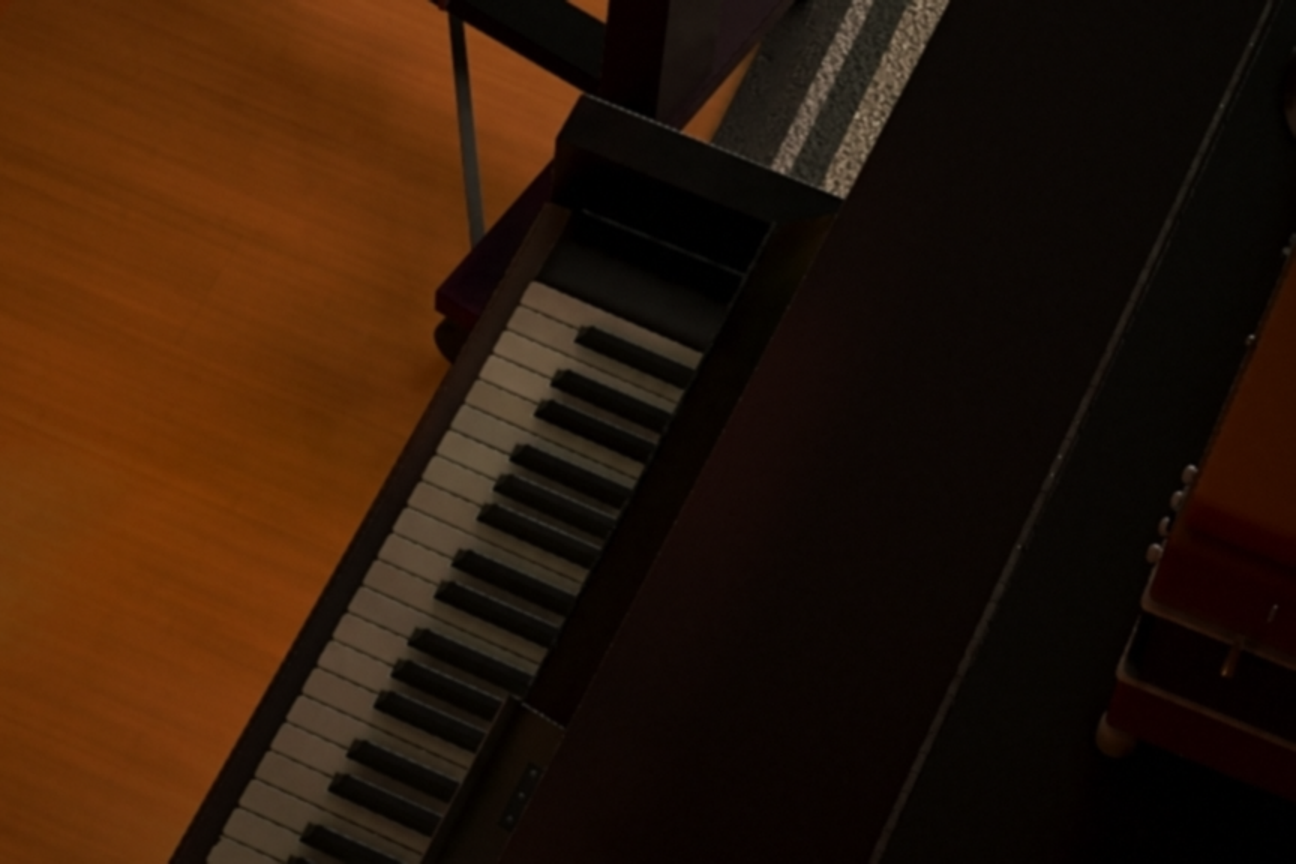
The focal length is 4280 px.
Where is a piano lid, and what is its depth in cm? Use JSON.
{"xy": [737, 716], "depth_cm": 223.3}
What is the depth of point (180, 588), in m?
3.76
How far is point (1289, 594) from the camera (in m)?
2.06
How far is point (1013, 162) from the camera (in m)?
2.44
